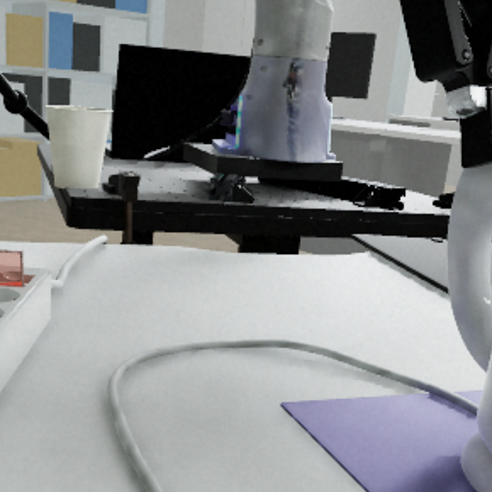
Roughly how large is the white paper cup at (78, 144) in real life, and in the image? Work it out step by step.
Real size ≈ 10.6 cm
Edge pixels: (78, 106), (78, 187)
Size in the image = 187 - 106 = 81 px
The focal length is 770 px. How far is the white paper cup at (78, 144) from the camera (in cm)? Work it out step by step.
Depth = focal length × real size / size in the image = 770 × 10.6 / 81 = 100.8 cm
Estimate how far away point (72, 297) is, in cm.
67.1
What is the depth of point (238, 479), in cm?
38.8
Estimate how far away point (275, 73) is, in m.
1.095
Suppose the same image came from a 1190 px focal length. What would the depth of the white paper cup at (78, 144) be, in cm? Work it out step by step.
Depth = focal length × real size / size in the image = 1190 × 10.6 / 81 = 155.7 cm
